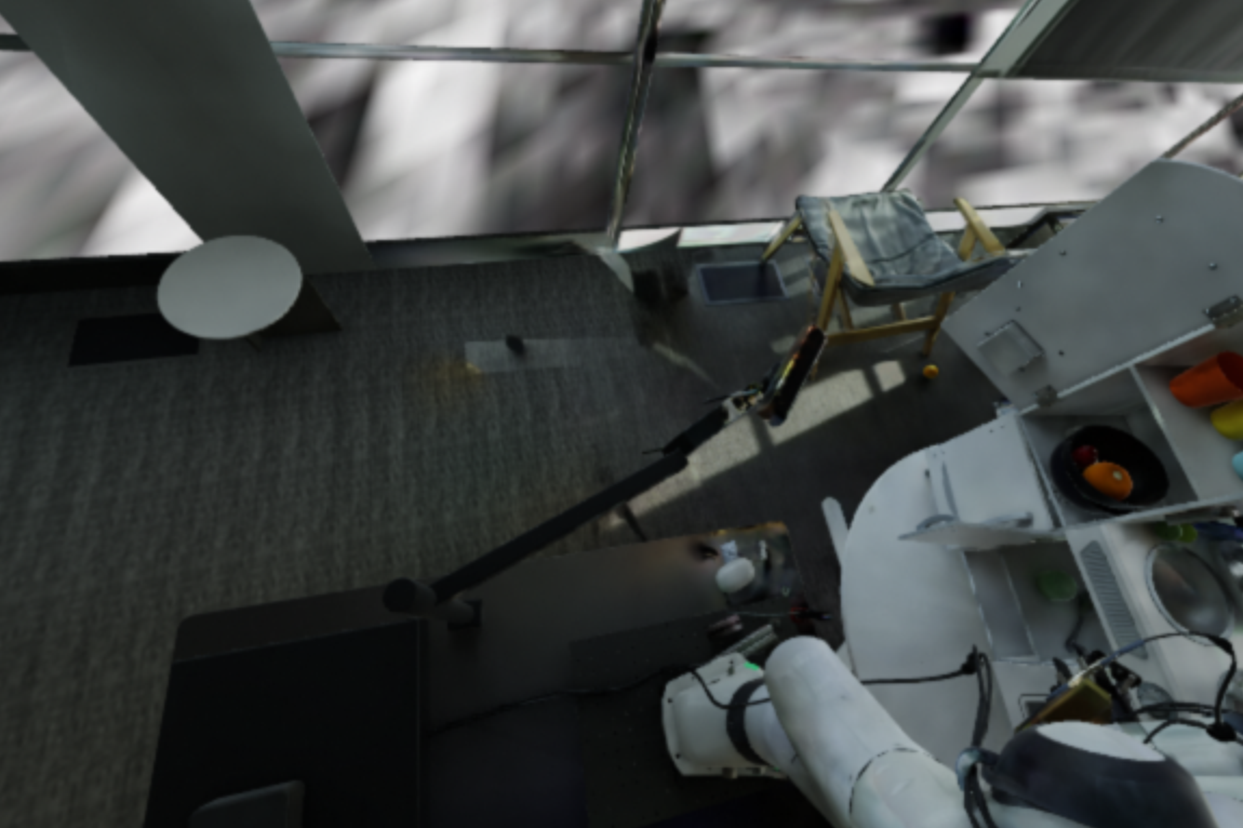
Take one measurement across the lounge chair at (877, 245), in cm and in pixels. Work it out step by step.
True size ≈ 79.6 cm
Edges: (828, 196), (946, 315)
Size in the image = √((946 − 828)² + (315 − 196)²) = 168 px
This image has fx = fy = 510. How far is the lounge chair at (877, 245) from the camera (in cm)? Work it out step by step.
Distance = focal length × true size / size in the image = 510 × 79.6 / 168 = 241.6 cm
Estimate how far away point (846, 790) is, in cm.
46.9
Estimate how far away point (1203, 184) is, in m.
0.748
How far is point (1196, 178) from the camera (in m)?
0.750
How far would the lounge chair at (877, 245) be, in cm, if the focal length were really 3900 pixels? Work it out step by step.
Distance = focal length × true size / size in the image = 3900 × 79.6 / 168 = 1847.9 cm
